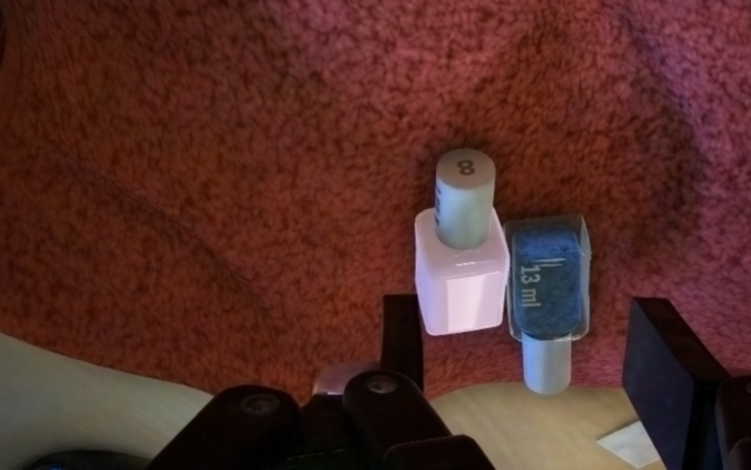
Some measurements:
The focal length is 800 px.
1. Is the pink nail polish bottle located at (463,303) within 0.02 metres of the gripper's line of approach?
Nope.
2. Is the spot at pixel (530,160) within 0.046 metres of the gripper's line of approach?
Yep.
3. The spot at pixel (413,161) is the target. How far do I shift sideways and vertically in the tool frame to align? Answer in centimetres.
2.2 centimetres to the left and 2.0 centimetres up.
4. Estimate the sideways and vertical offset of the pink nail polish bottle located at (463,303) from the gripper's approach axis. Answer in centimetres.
0.4 centimetres to the left and 3.0 centimetres down.
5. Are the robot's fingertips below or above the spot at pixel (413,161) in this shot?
Below.
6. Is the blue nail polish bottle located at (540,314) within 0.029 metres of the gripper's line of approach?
Nope.
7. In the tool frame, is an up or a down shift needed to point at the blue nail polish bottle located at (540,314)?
Down.
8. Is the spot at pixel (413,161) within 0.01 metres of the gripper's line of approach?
Nope.
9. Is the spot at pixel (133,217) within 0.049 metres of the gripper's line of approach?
Nope.
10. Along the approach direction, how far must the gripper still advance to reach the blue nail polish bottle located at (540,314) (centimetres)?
9.0 centimetres.
